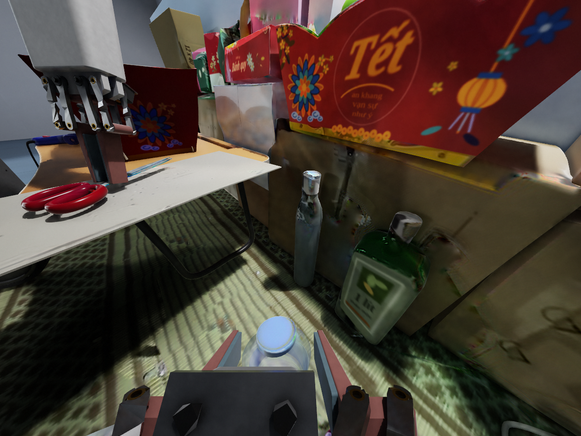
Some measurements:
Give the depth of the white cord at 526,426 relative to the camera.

Looks like 24.2 cm.

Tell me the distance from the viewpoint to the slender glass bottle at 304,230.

Roughly 32.9 cm from the viewpoint.

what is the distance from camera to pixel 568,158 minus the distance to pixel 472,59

7.3 cm more distance.

